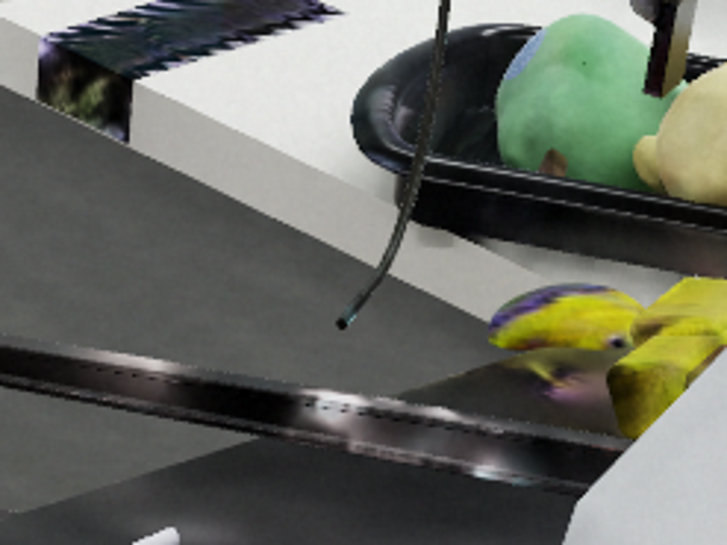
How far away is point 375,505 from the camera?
9.481ft

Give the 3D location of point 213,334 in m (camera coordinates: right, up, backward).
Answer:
(-0.082, -0.034, -5.033)

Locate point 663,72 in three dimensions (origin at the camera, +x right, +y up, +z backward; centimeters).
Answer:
(10.4, 6.9, -318.4)

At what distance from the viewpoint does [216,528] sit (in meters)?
2.86

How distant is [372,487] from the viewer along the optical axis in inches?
114.28

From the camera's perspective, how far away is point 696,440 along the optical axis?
2632 mm

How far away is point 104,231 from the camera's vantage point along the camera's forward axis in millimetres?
5155

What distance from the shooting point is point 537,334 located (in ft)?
9.78

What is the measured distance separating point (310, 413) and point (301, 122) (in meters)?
0.40

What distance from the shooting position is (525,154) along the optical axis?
320.4cm

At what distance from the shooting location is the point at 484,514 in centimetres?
289.1

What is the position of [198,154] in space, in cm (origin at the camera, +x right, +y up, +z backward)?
(-5.9, 4.2, -329.4)

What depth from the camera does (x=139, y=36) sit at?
3350 mm
